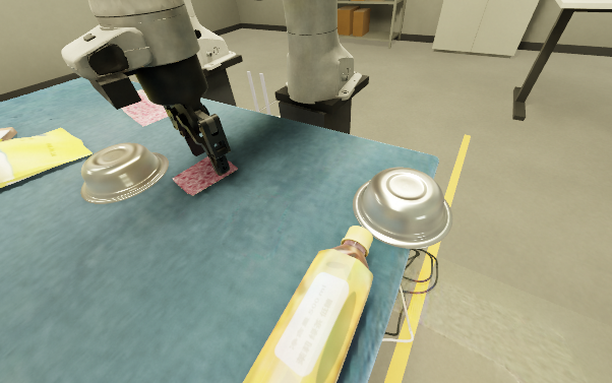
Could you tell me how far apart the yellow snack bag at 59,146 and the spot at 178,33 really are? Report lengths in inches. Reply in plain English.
It comes to 17.0 inches.
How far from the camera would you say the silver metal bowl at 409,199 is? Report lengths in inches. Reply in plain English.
Around 11.7 inches.
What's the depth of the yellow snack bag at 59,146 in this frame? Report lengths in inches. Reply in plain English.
About 20.0 inches from the camera.
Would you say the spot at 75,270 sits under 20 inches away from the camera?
Yes
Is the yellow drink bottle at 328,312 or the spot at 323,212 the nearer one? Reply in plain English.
Should be the yellow drink bottle at 328,312.
